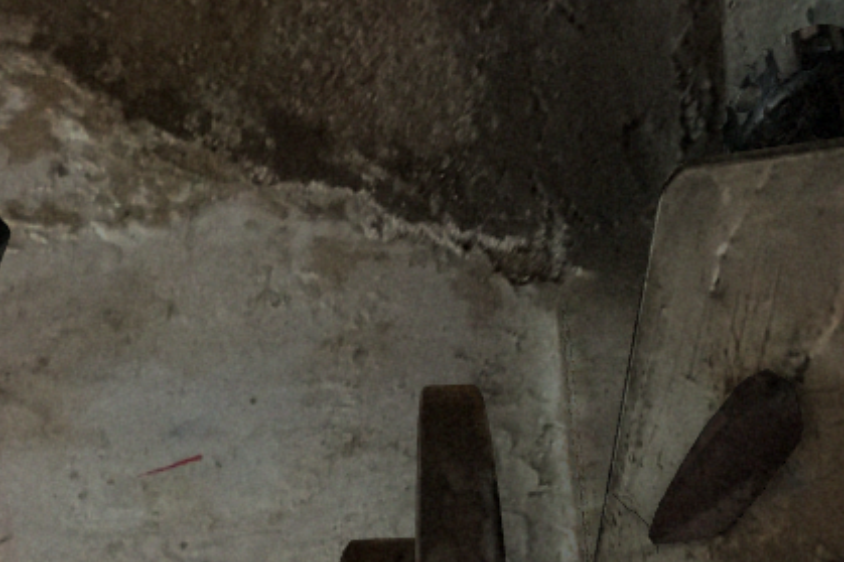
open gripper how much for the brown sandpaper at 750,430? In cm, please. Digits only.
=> 3.4
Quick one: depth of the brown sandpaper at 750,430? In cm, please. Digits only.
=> 20.6
